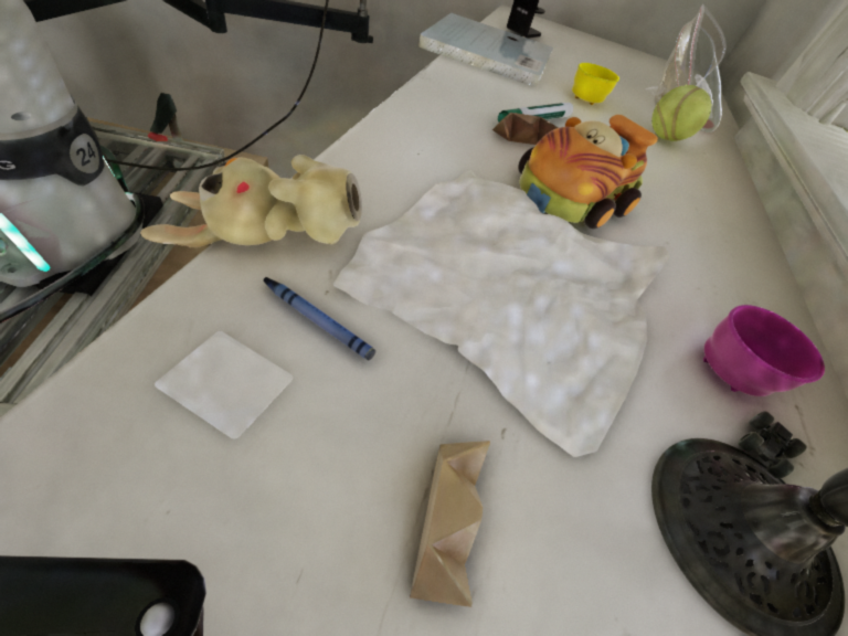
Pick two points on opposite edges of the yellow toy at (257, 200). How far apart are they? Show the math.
Real size ≈ 12.3 cm
Endpoints: (181, 202), (360, 198)
Size in the image = √((360 - 181)² + (202 - 198)²) = 179 px
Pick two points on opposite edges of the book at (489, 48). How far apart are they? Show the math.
Real size ≈ 18.1 cm
Endpoints: (428, 28), (545, 67)
Size in the image = √((545 - 428)² + (67 - 28)²) = 123 px
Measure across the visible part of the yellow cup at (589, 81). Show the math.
Real size ≈ 5.3 cm
Endpoints: (575, 76), (611, 91)
Size in the image = √((611 - 575)² + (91 - 76)²) = 39 px
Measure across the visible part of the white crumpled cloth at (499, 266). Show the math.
Real size ≈ 19.9 cm
Endpoints: (413, 205), (639, 366)
Size in the image = √((639 - 413)² + (366 - 205)²) = 277 px
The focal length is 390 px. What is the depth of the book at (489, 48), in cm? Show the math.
Depth = focal length · real size / size in the image = 390 · 18.1 / 123 = 57.4 cm
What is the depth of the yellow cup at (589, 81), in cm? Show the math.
Depth = focal length · real size / size in the image = 390 · 5.3 / 39 = 53.0 cm
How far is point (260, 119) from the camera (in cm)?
120.6
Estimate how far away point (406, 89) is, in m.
0.458
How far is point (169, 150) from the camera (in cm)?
60.9
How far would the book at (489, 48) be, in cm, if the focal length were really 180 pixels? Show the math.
Depth = focal length · real size / size in the image = 180 · 18.1 / 123 = 26.5 cm
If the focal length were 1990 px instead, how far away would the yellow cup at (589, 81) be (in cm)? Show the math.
Depth = focal length · real size / size in the image = 1990 · 5.3 / 39 = 270.4 cm
